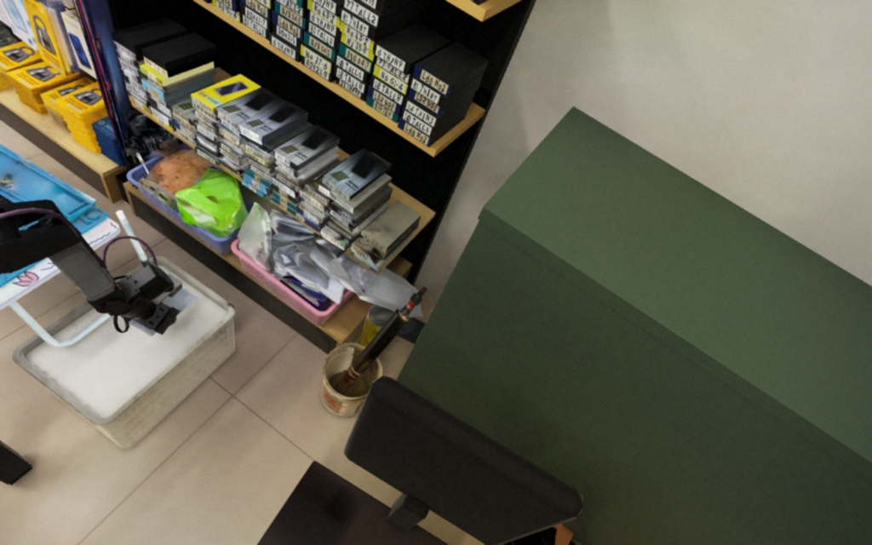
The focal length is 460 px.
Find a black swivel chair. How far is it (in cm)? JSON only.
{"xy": [431, 438], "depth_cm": 66.7}
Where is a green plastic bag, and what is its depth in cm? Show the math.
Position in the image: (198, 205)
Endpoints: (189, 223), (239, 186)
Size in pixels = sqrt((239 - 189)^2 + (223 - 186)^2) = 62 px
True size: about 18.9 cm
Depth = focal length * true size / size in pixels = 460 * 18.9 / 62 = 140.2 cm
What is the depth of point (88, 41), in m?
1.285
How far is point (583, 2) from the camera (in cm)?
97.6
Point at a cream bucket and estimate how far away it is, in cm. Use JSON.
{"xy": [349, 393], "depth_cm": 152.8}
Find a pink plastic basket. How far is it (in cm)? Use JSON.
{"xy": [255, 271], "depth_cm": 145.0}
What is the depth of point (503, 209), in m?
0.800
